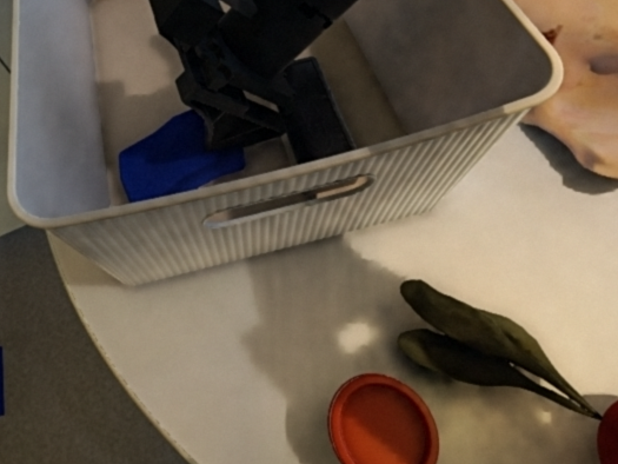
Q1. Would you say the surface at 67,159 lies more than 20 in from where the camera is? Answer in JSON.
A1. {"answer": false}

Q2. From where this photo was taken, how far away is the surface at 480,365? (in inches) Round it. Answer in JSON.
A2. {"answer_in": 13}

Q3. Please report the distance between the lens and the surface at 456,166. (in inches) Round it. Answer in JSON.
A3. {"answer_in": 12}

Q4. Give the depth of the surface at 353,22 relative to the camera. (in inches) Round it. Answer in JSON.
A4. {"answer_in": 17}

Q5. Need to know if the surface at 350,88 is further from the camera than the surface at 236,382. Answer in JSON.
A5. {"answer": true}

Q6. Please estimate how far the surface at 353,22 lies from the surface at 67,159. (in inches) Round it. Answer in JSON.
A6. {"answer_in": 12}

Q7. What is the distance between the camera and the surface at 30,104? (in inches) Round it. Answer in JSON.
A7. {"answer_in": 9}

